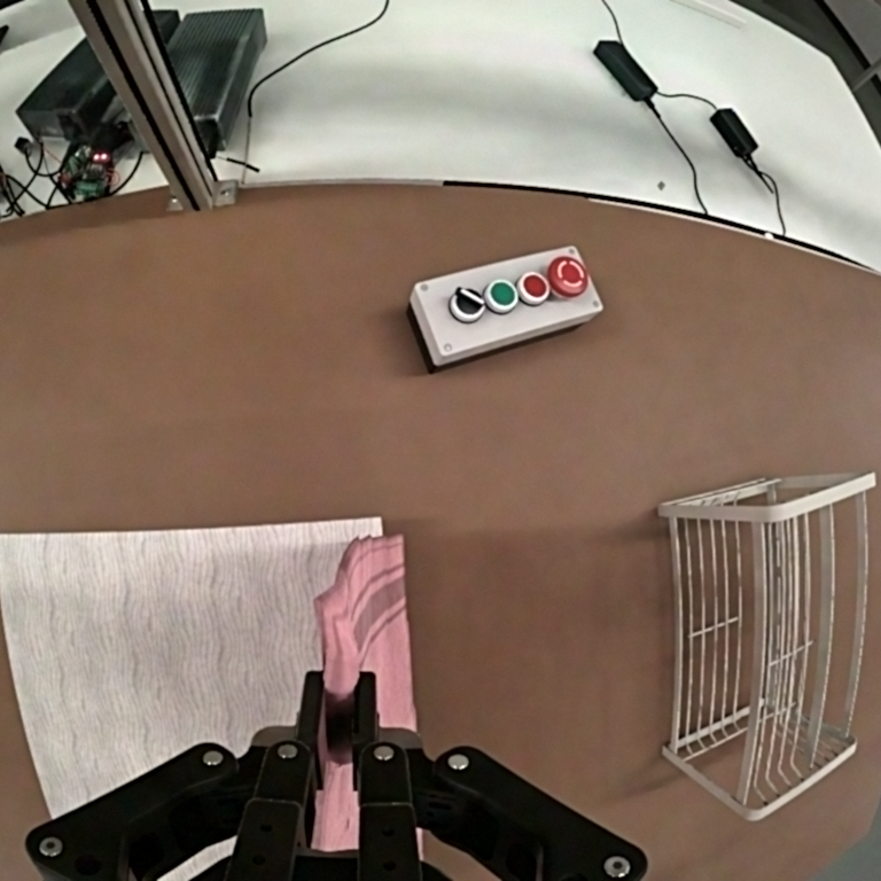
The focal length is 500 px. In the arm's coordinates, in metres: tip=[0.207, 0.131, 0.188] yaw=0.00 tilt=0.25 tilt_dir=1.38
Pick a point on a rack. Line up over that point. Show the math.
Rack: at (769, 514)
Where the gripper would land: (343, 583)
Gap right in the image ≈ 0.337 m
Gap up in the image ≈ 0.045 m
Image right, in the arm's axes = (cos(yaw), sin(yaw)) = (cos(0.00), sin(0.00)) = (1.000, 0.000)
Image up, in the arm's axes = (-sin(yaw), cos(yaw)) = (0.000, 1.000)
Move = gap right × image right + gap up × image up = 0.337 × (1.000, 0.000) + 0.045 × (0.000, 1.000) = (0.337, 0.045) m
New position = tip + move = (0.207, 0.131) + (0.337, 0.045) = (0.544, 0.176) m
Distance to move = √(0.337² + 0.045²) = 0.340 m
Lined up to begin with (within 0.02 m)? 0.340 ≥ 0.02, so no
